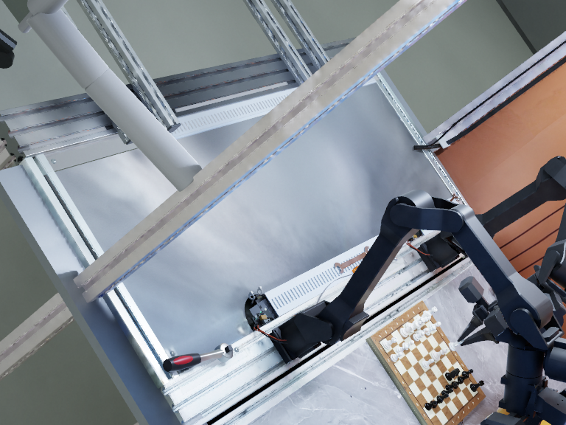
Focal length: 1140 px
Tell me the distance from the viewpoint to the spot at column 112, row 384.
(1) 275cm (2) 180cm
-> (1)
Verify: the ratchet wrench at column 225, row 353 has smaller depth from the camera than the spot at column 179, row 105.
(1) Yes (2) No
-> (1)
Depth estimate for the spot at column 354, row 189, please.
(1) 249cm (2) 121cm
-> (1)
What's the camera's distance to the spot at column 281, row 43?
(1) 255cm (2) 519cm
-> (1)
